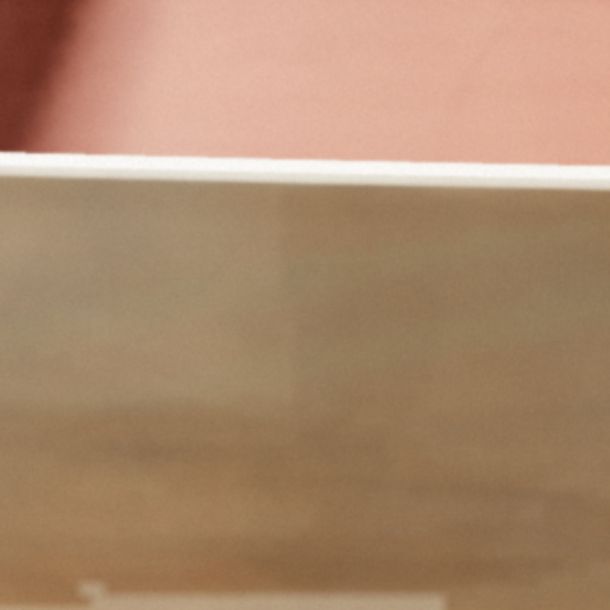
Query: How much greater is the camera distance to the spot at pixel (293,119) than to the spot at pixel (478,243)? Report lengths in mm.
Result: 146
Query: Depth reading at the spot at pixel (5,219)? Report lengths in mm.
Result: 74
Query: Guess how far the spot at pixel (81,32) is from the lens. Report lengths in mm.
Result: 244
Query: Can you tell how far the spot at pixel (425,598) is from the camera? Report lengths in mm.
Result: 115
Query: The spot at pixel (279,386) is how far from the camera? Report lengths in mm.
Result: 88
Query: From the camera, how far is the spot at pixel (398,601)? Report lengths in mm.
Result: 116
